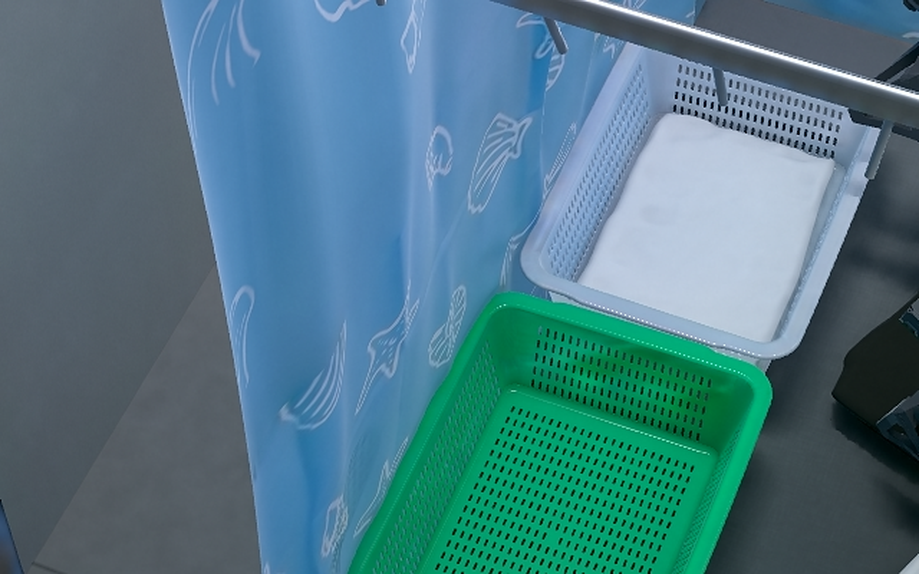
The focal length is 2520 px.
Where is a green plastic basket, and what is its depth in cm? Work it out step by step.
Pixel: (730, 401)
Opposite edges: (422, 419), (719, 533)
Apparent size = sqrt((719 - 422)**2 + (533 - 419)**2) = 318 px
True size ~ 27.4 cm
Distance from the camera = focal length * true size / apparent size = 2520 * 27.4 / 318 = 217.1 cm
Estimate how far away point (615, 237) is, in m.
2.379
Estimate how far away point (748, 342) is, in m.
2.211
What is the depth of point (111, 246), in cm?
299.2
